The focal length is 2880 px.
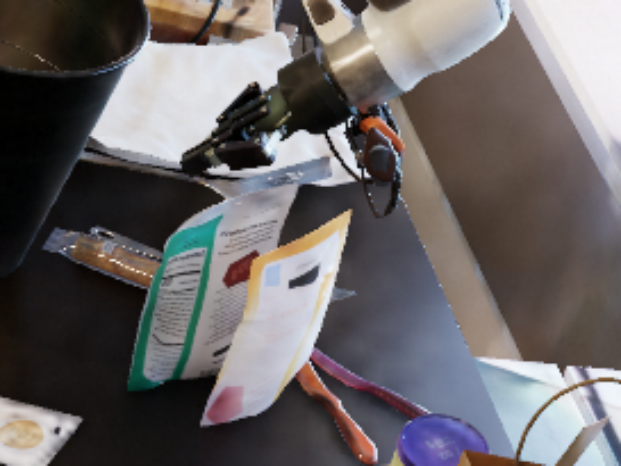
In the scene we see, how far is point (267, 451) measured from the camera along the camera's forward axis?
8.560 ft

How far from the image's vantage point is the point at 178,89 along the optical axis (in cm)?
305.9

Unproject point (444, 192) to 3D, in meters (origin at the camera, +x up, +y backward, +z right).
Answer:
(0.062, -4.363, 0.202)

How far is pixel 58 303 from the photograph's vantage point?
2706 mm

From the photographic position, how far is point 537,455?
328.4 centimetres

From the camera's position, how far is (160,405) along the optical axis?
2619mm

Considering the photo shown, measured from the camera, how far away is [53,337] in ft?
8.721

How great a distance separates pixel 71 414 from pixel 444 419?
1.102 ft

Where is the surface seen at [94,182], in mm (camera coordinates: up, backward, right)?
(50, -2898, -217)

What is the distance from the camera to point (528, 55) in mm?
4132

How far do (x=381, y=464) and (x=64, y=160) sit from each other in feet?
1.319

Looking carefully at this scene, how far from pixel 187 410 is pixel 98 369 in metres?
0.091

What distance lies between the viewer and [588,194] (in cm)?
390.9

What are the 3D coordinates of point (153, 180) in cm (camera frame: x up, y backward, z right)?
(5.3, -293.4, -16.0)

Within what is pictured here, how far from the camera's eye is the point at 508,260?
4125mm

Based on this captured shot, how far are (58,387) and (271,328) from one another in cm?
20.2
